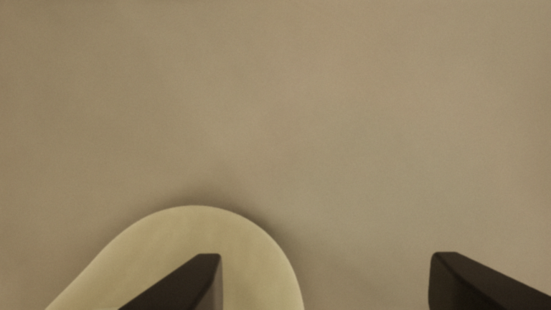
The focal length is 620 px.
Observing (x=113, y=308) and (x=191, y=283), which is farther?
(x=113, y=308)

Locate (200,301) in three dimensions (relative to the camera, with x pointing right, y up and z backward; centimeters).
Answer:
(-1.0, -2.0, -8.5)

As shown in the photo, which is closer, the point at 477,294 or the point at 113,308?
the point at 477,294

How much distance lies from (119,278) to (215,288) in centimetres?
7.3

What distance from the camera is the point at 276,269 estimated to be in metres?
0.201

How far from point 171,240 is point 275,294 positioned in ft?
0.119

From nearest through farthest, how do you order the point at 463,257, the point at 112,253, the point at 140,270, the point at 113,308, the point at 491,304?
1. the point at 491,304
2. the point at 463,257
3. the point at 113,308
4. the point at 140,270
5. the point at 112,253

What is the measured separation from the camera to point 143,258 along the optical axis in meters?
0.174

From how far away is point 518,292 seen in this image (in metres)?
0.086

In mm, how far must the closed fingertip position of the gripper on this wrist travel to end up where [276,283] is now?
82

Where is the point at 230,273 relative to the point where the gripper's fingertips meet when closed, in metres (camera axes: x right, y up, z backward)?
(-0.021, -0.011, -0.063)

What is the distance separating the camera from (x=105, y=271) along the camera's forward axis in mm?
169

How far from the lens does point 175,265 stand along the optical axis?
0.168 m

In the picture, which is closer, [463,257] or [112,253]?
[463,257]

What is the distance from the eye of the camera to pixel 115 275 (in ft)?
0.535

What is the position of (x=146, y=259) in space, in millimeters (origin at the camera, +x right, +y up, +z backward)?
(-36, -29, -173)

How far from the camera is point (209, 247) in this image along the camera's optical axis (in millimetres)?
187

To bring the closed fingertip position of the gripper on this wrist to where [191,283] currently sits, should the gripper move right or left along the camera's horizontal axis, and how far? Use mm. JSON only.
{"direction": "left", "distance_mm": 21}

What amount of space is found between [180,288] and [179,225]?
117mm

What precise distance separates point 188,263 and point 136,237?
0.102m

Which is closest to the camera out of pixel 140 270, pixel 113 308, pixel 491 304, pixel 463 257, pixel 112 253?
pixel 491 304

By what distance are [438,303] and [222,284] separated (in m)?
0.037

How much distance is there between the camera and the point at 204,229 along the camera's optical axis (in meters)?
0.202

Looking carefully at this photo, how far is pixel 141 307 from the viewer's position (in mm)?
81

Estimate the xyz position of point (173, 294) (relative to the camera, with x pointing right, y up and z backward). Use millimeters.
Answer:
(-14, -19, -86)

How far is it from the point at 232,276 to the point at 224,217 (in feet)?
0.163

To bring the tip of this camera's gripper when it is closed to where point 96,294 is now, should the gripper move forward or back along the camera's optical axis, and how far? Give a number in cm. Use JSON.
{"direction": "forward", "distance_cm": 4.1}
